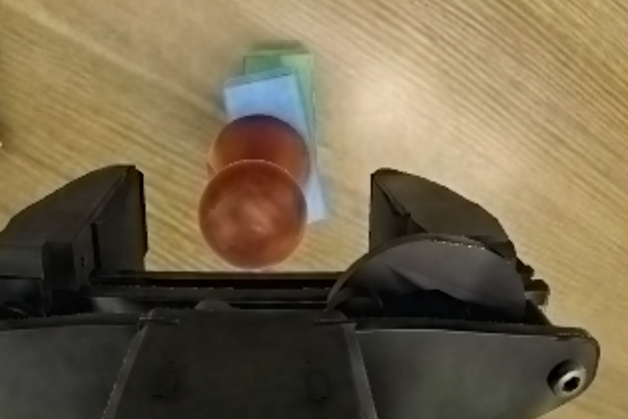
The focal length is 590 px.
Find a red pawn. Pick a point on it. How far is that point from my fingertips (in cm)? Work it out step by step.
Where the fingertips would meet: pixel (256, 217), depth ≈ 13.7 cm
Red pawn: pixel (262, 156), depth ≈ 19.5 cm
Ahead = object depth - fingertip depth = 19.5 - 13.7 = 5.8 cm
Right of the fingertips ≈ 0.1 cm
Down from the fingertips ≈ -1.4 cm
Distance = √(ahead² + right² + down²) = √(5.8² + 0.1² + (-1.4)²) = 6.0 cm
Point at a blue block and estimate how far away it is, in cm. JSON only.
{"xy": [260, 92], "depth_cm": 22.1}
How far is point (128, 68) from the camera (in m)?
0.277
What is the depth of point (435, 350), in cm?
7.2
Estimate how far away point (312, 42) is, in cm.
27.4
